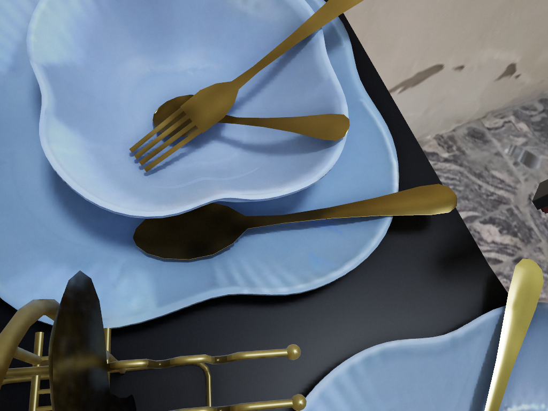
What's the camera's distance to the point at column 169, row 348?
11.3 inches
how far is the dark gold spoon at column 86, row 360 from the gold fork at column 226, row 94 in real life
9.0 inches
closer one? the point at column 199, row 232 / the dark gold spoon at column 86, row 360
the dark gold spoon at column 86, row 360
